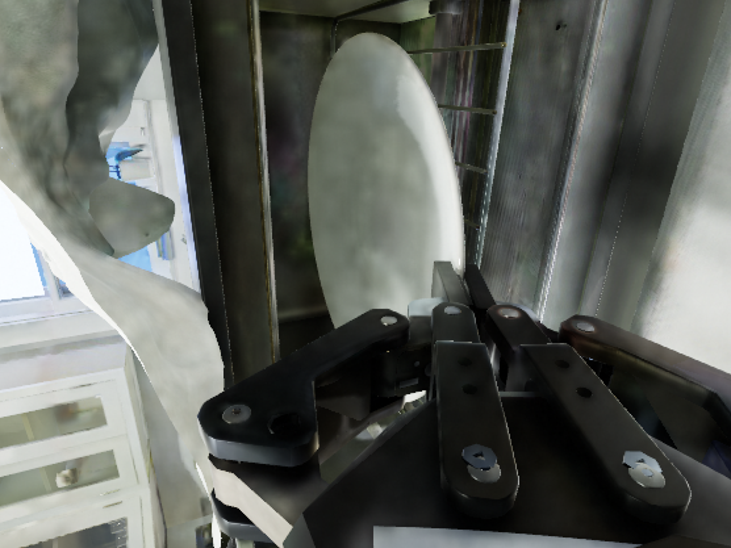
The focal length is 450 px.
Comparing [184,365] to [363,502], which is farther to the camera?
[184,365]

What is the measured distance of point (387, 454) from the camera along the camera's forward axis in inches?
3.15

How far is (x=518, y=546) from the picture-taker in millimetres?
63

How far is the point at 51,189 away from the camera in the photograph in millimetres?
174

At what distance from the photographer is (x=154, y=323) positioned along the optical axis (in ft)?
0.467

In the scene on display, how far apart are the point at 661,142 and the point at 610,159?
2.7cm

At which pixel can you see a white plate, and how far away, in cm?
(392,174), 21.7 cm

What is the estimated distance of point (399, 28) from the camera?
36.0 centimetres

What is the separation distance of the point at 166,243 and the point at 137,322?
199.2 centimetres

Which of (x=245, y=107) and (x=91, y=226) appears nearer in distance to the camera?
(x=245, y=107)

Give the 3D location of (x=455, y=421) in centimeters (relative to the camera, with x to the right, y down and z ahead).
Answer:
(1.6, 2.6, 7.8)

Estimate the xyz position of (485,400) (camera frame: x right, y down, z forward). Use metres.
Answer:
(0.022, 0.024, 0.083)

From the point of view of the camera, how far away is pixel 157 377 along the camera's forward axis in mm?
124

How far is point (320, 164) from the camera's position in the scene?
28.1cm

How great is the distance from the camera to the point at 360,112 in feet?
0.761

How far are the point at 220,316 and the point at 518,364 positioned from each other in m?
0.114

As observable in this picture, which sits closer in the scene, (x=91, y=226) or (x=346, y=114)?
(x=91, y=226)

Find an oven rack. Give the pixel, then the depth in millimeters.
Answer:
(513,20), 170 millimeters

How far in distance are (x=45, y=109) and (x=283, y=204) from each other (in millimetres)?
237
